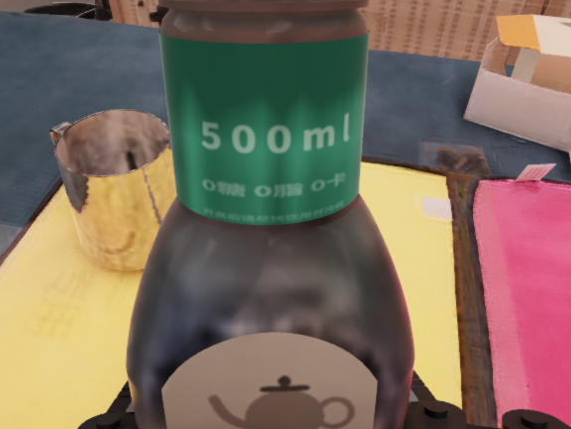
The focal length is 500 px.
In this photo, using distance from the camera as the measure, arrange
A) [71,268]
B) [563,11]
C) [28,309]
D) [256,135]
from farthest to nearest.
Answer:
[563,11] > [71,268] > [28,309] > [256,135]

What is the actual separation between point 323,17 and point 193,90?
2.4 cm

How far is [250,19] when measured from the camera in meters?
0.076

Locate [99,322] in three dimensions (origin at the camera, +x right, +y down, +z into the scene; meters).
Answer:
(-0.107, 0.062, 0.291)

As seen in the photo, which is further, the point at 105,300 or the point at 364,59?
the point at 105,300

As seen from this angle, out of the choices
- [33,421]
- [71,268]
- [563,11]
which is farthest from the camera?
[563,11]

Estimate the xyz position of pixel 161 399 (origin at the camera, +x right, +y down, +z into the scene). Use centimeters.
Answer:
(-2.3, 3.4, 9.3)

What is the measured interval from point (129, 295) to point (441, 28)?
93.3 centimetres

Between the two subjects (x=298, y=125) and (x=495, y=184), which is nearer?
(x=298, y=125)

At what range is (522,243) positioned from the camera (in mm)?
338

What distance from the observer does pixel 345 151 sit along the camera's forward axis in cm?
9.0

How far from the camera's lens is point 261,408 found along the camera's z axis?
94 millimetres

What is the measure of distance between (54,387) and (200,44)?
0.244 m

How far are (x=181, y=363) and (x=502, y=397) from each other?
0.228 m

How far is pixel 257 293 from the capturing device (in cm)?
8.9

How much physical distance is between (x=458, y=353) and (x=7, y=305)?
0.861 feet

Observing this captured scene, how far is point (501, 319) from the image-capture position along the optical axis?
0.296m

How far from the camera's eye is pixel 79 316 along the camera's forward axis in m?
0.294

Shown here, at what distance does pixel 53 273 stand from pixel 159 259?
0.250 m

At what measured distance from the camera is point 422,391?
0.126 metres

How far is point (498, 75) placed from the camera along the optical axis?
40.6 cm

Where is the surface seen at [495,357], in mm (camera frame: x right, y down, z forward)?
(117, 80, 279)

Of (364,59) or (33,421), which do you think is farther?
(33,421)
